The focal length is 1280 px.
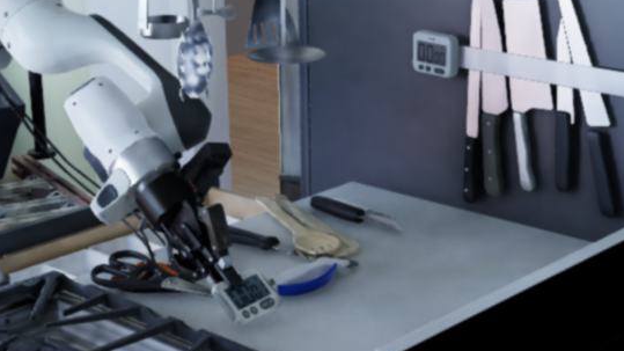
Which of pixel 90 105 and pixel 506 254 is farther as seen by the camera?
pixel 506 254

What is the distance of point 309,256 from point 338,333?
0.263m

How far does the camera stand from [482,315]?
1439 millimetres

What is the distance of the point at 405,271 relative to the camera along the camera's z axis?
183.2 cm

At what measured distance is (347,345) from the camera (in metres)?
1.594

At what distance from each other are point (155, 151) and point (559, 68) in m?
0.618

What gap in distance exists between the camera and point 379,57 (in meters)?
2.155

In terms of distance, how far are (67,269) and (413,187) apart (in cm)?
61.9

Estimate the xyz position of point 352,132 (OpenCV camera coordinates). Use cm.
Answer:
(7.1, -7.5, 223.8)

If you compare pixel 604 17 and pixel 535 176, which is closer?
pixel 604 17

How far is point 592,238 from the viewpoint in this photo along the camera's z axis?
1933mm

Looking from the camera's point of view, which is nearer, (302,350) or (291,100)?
(302,350)

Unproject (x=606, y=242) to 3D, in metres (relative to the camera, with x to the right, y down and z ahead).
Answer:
(0.377, 0.086, 1.644)

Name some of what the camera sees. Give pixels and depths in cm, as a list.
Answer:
- knife (604,185): 187.5 cm
- steel ladle (153,29): 143.1 cm
- black handled peeler (352,211): 203.2 cm
- digital timer (256,295): 166.4 cm

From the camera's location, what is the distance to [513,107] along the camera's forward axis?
1963 millimetres

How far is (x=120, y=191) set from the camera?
1.681 meters

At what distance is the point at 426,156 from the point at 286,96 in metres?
0.349

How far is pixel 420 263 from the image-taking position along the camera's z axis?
1862 mm
